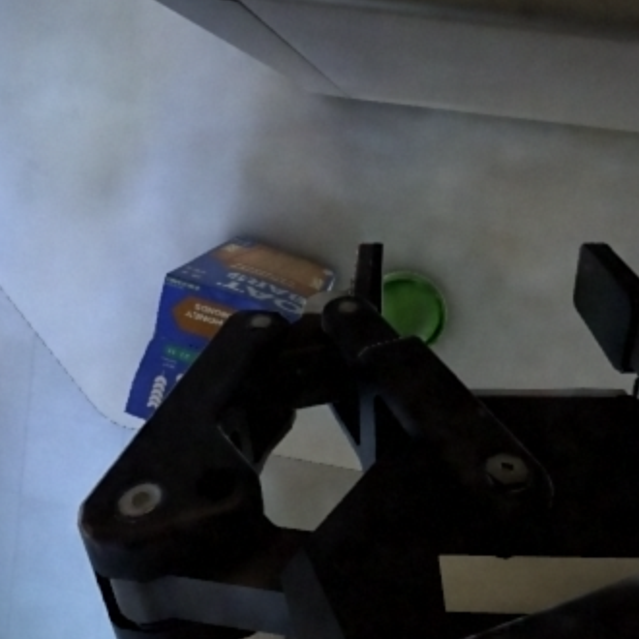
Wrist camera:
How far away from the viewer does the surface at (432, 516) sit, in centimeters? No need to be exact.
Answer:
~8 cm.
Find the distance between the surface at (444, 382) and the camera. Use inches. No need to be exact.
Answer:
~4 in.
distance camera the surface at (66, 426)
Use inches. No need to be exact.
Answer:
~56 in.
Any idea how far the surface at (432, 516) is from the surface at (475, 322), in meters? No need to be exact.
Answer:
~0.39 m.
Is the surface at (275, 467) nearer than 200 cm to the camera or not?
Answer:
Yep.
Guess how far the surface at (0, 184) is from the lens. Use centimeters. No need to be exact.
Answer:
~47 cm.
